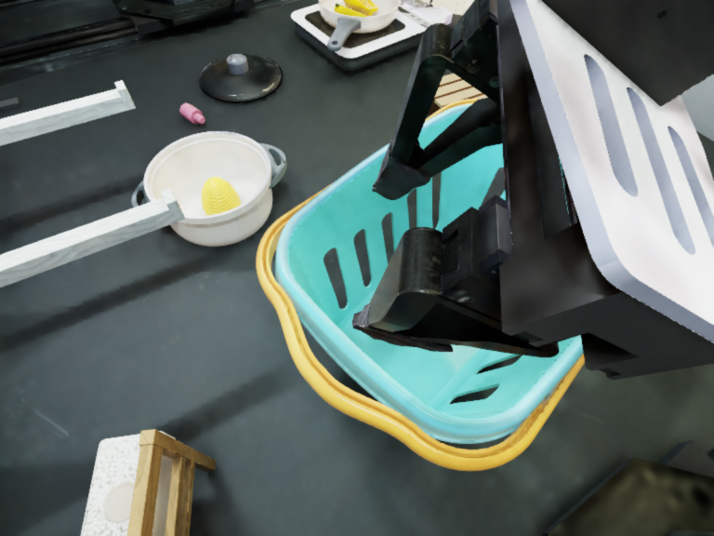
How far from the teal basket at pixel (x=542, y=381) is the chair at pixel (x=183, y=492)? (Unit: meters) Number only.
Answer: 0.21
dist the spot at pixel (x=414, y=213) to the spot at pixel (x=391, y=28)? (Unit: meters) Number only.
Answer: 0.33
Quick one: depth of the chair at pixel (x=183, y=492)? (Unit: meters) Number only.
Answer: 0.23
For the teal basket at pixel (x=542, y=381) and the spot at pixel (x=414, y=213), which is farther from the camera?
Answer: spot at pixel (x=414, y=213)
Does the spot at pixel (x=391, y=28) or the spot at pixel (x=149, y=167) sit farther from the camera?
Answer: spot at pixel (x=391, y=28)
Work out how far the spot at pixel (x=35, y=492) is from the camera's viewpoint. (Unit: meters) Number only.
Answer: 0.28
